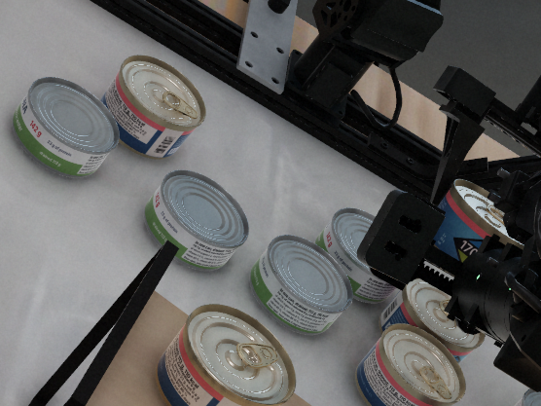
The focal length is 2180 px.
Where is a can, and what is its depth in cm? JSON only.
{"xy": [62, 129], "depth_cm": 178.0}
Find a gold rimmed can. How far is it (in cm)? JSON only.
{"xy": [234, 376], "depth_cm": 142.2}
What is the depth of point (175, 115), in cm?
187.2
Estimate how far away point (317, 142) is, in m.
2.061
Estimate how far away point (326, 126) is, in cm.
205.5
